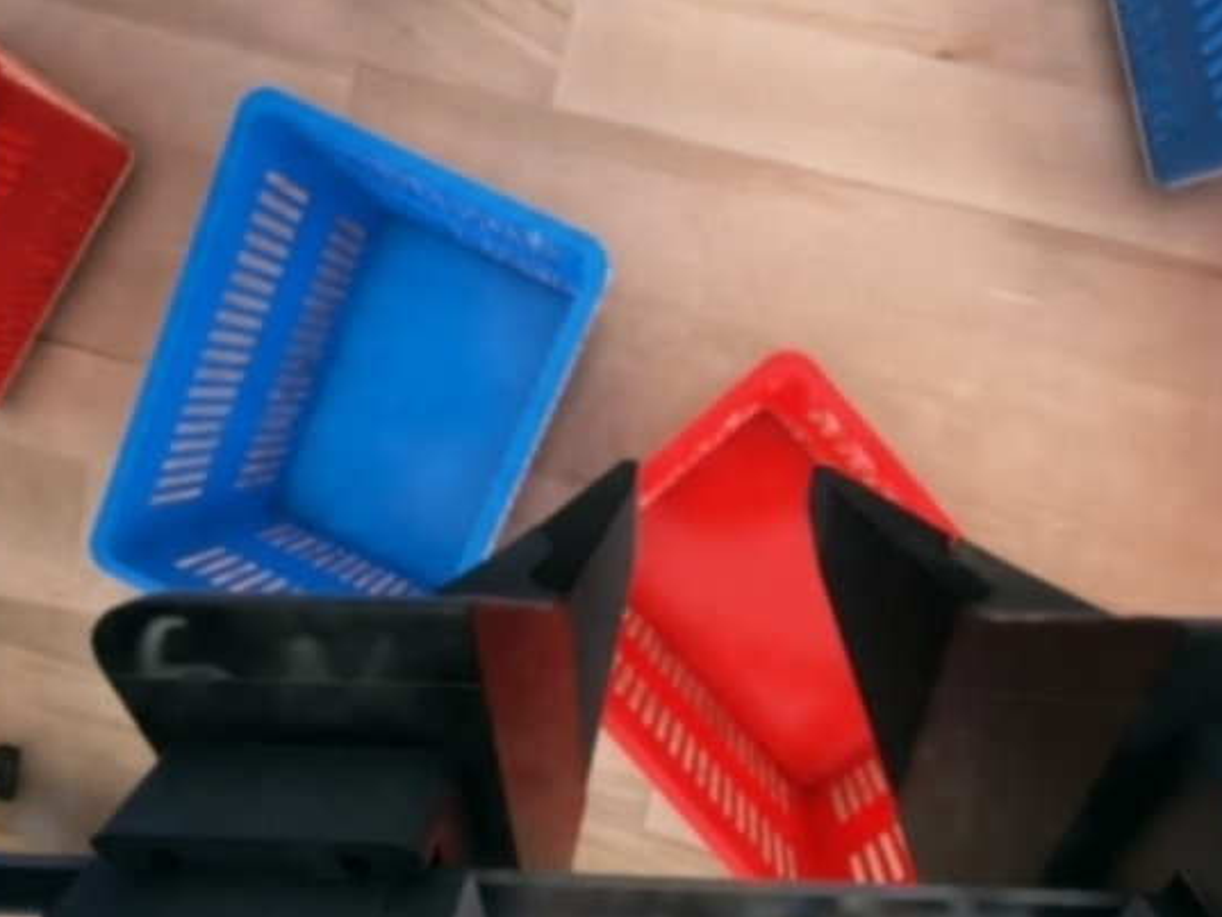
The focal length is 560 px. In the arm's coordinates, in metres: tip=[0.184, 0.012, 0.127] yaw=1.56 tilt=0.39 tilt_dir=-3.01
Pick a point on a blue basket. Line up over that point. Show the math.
Blue basket: pixel (413, 383)
Going straight down, the gripper lands at: (716, 445)
Error right in the image: about -0.120 m
Error up in the image: about 0.022 m
Image right, in the arm's axes = (cos(yaw), sin(yaw)) = (cos(1.56), sin(1.56)) = (0.011, 1.000)
Image up, in the arm's axes = (-sin(yaw), cos(yaw)) = (-1.000, 0.011)
Move = error right * image right + error up * image up = -0.120 * (0.011, 1.000) + 0.022 * (-1.000, 0.011) = (-0.023, -0.120) m
New position = tip + move = (0.184, 0.012) + (-0.023, -0.120) = (0.161, -0.108) m
Length of the move = sqrt((-0.023)^2 + (-0.120)^2) = 0.122 m
Lined up already (within 0.02 m)? 0.122 >= 0.02, so no
